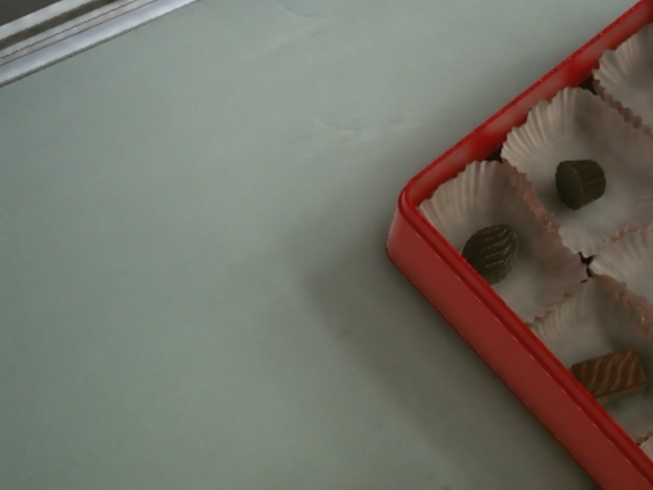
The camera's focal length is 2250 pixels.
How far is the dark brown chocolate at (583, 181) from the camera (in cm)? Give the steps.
True size ≈ 2.6 cm
Edge pixels: (557, 188), (605, 176)
Apparent size = √((605 - 557)² + (188 - 176)²) = 49 px
Depth = focal length · true size / apparent size = 2250 · 2.6 / 49 = 119.4 cm
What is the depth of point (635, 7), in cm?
109.9
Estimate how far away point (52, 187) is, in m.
1.091
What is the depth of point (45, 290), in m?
1.069
